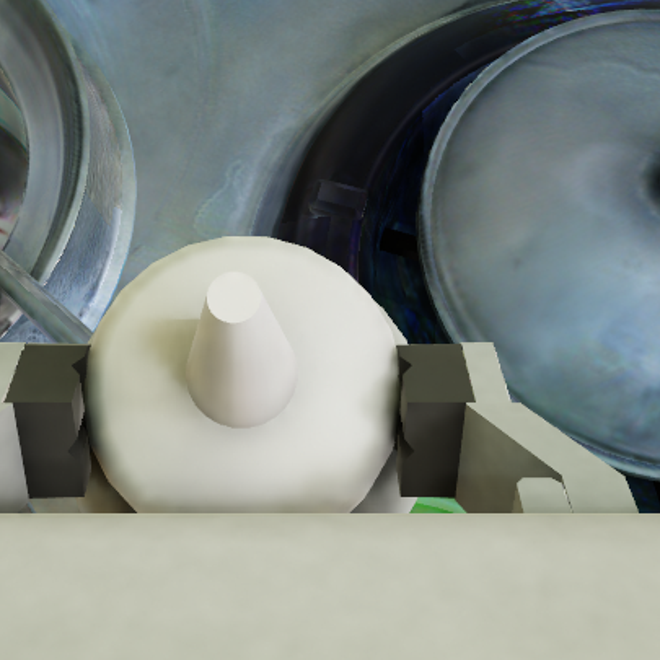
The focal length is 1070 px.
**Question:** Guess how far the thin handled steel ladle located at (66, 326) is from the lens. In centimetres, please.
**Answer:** 50.9

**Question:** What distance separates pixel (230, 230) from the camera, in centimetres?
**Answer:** 64.1

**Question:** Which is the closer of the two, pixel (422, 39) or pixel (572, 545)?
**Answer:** pixel (572, 545)

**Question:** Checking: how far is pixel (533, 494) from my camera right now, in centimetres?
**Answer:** 13.2

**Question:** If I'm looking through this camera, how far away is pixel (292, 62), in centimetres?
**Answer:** 67.5

